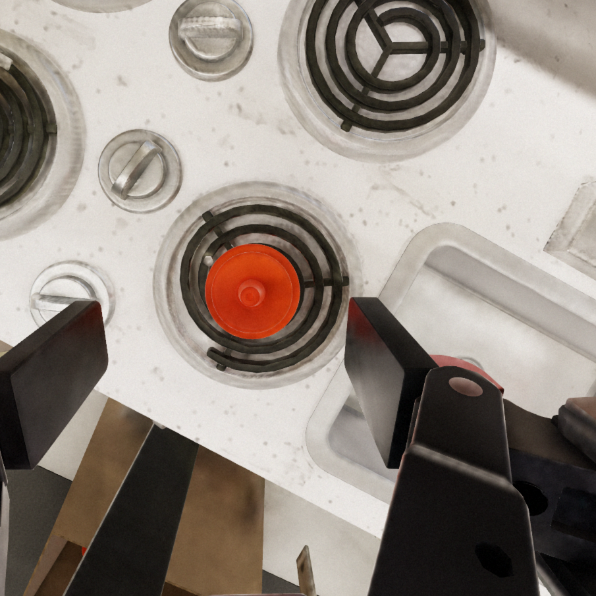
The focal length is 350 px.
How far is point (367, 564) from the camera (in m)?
0.82
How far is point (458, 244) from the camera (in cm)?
22.6
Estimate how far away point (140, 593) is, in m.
0.30
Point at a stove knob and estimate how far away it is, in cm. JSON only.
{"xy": [213, 24], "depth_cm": 20.1}
